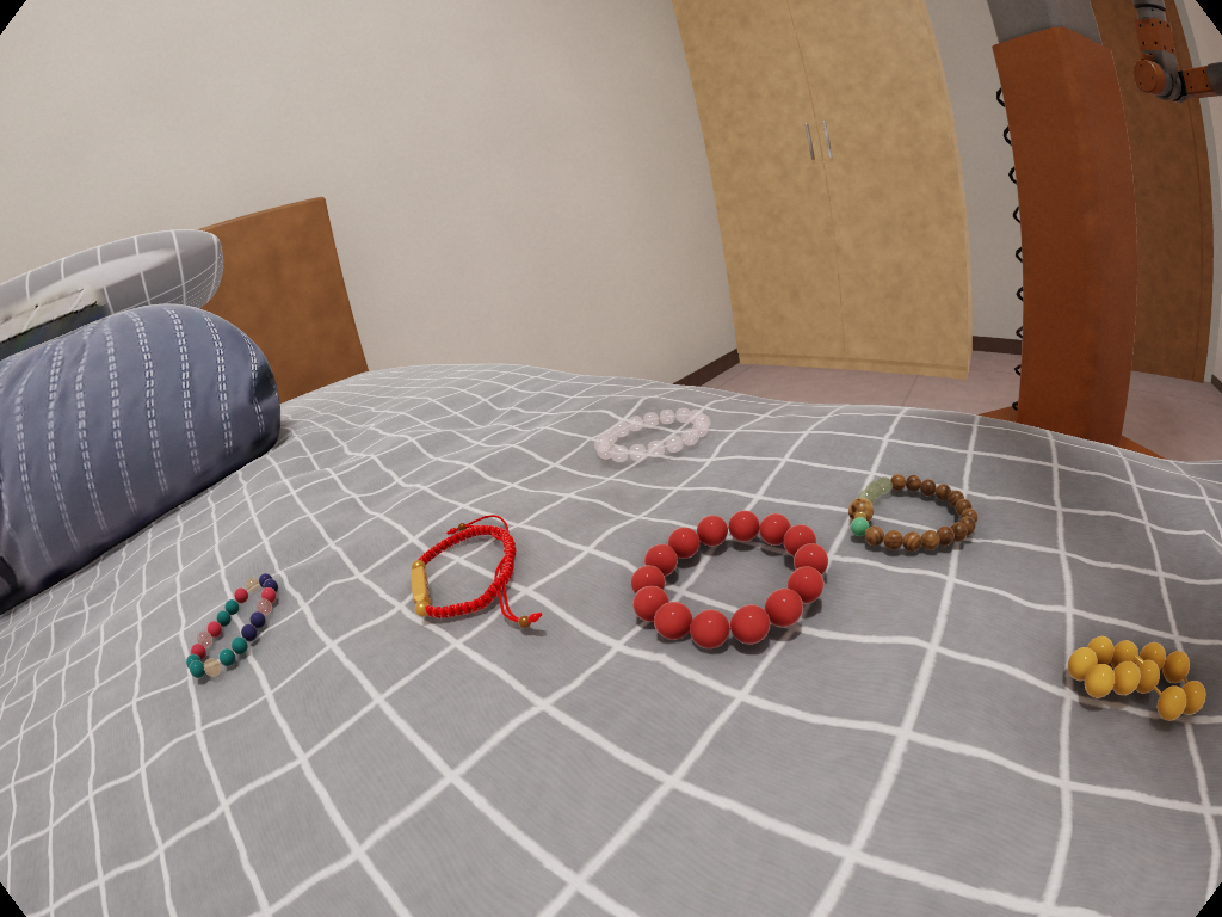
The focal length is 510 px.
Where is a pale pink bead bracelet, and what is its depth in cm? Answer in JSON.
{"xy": [606, 450], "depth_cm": 32.8}
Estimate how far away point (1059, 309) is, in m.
0.468
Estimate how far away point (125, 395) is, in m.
0.321
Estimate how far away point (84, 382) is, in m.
0.294
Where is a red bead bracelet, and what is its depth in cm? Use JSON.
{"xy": [741, 523], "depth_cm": 20.7}
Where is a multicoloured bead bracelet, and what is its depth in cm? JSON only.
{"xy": [270, 597], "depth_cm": 22.1}
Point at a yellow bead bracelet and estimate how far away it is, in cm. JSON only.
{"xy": [1147, 675], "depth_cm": 8.1}
